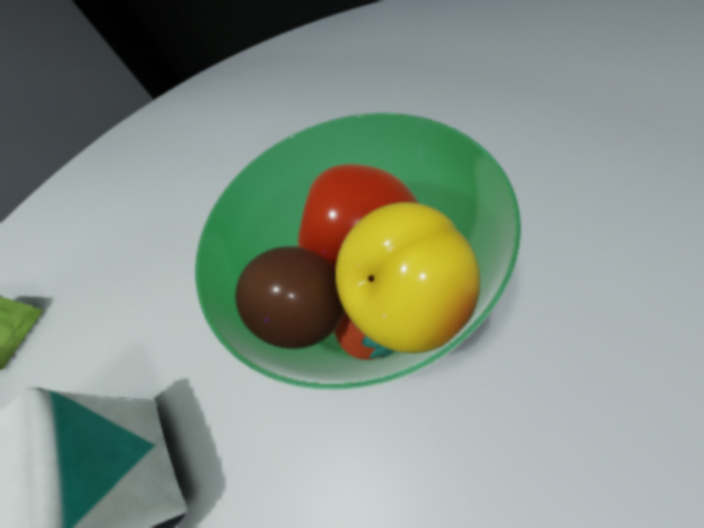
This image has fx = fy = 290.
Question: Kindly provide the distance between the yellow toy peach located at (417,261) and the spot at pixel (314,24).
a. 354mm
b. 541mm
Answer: b. 541mm

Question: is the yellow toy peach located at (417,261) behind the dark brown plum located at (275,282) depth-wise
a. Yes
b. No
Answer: b. No

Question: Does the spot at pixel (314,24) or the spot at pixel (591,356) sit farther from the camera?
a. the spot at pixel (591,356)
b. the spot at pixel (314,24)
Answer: b. the spot at pixel (314,24)

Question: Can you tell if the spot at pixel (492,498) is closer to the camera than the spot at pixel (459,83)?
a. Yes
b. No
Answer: a. Yes

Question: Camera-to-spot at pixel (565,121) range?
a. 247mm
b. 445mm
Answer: a. 247mm

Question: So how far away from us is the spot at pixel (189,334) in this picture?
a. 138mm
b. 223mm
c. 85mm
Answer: b. 223mm

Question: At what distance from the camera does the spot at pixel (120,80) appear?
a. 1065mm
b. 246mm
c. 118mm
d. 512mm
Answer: a. 1065mm

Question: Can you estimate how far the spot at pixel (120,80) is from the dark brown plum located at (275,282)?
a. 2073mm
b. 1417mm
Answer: b. 1417mm

